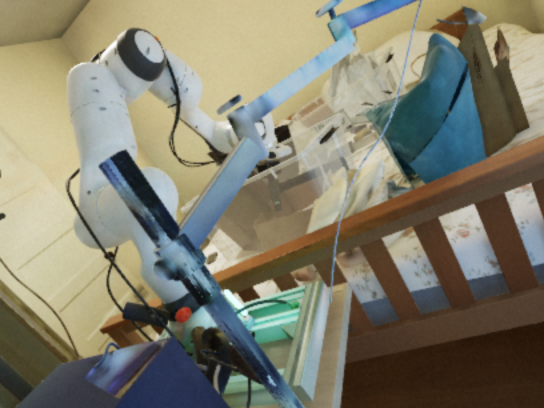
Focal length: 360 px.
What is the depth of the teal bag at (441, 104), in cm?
83.9
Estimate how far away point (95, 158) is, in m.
0.66
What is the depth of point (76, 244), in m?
2.47
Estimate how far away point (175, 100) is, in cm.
88.6
